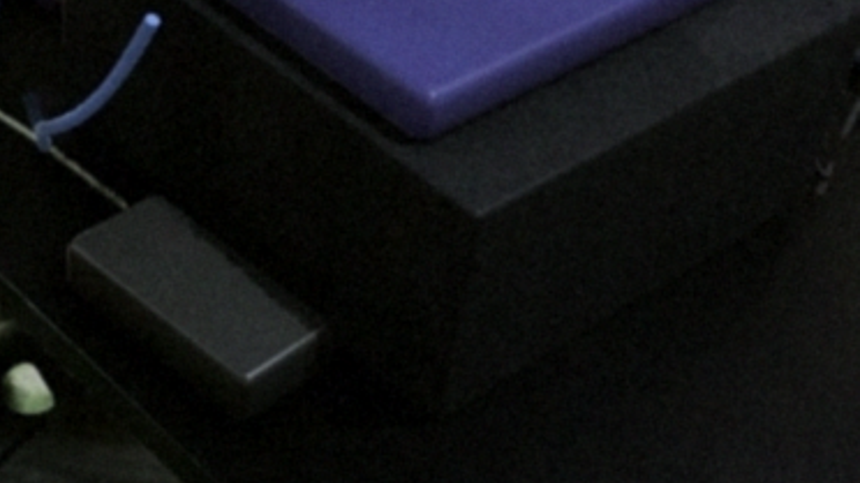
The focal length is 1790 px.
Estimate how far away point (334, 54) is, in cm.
81.3
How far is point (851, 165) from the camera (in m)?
1.03
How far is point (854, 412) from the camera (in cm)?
88.1
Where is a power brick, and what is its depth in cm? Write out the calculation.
Position in the image: (213, 287)
Edges: (98, 224), (300, 385)
Span in the image = sqrt((300 - 98)^2 + (385 - 224)^2) = 258 px
True span ≈ 13.2 cm
Depth = focal length * true span / span in the image = 1790 * 13.2 / 258 = 91.6 cm
